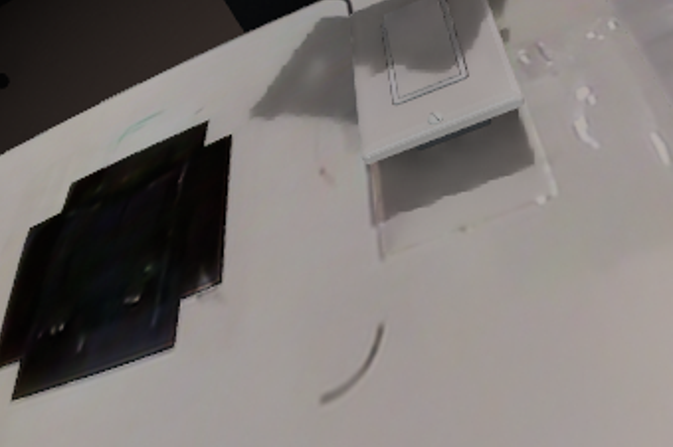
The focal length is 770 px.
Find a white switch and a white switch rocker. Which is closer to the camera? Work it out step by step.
White switch: at (474, 111), depth ≈ 28.8 cm
White switch rocker: at (430, 54), depth ≈ 31.9 cm
Depths: 28.8 < 31.9
Closer to the camera: white switch
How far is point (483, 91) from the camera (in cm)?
29.2
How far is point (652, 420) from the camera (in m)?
0.212
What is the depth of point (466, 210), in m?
0.294
